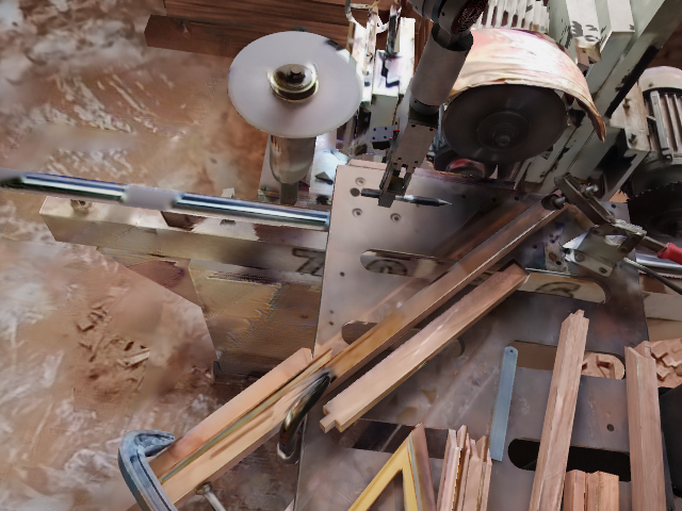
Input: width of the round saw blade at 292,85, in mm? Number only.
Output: 248
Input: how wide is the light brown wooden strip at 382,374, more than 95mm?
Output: nope
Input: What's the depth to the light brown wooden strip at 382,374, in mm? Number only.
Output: 870
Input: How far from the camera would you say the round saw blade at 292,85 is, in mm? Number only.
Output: 1107
